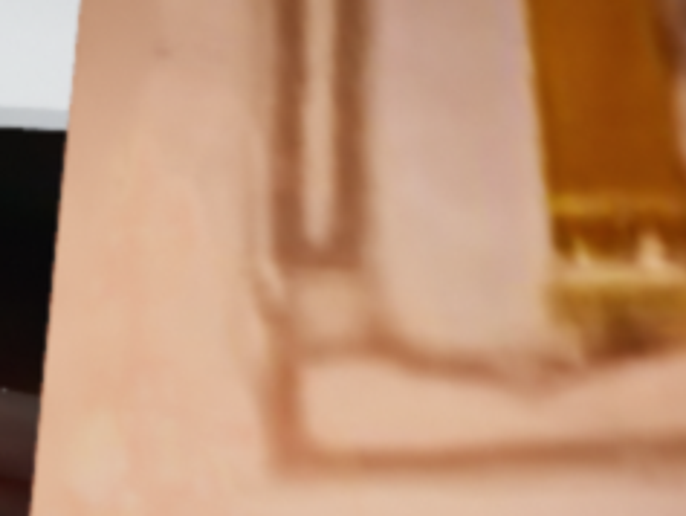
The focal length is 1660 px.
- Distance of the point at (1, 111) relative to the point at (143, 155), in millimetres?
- 14 mm
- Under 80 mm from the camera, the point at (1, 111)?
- no
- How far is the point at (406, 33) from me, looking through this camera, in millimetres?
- 140 mm
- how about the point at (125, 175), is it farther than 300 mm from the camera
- no
